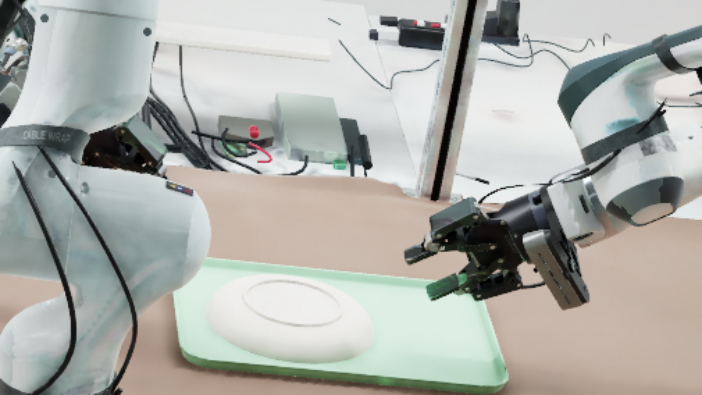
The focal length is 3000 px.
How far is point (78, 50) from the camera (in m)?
2.694
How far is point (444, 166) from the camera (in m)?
3.823
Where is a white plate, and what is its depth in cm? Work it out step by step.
Position in the image: (281, 319)
Endpoints: (207, 304), (373, 332)
Apparent size = √((373 − 207)² + (332 − 304)²) = 168 px
True size ≈ 19.5 cm
Distance = focal length × true size ÷ apparent size = 3000 × 19.5 ÷ 168 = 348.2 cm
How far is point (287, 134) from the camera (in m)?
3.980
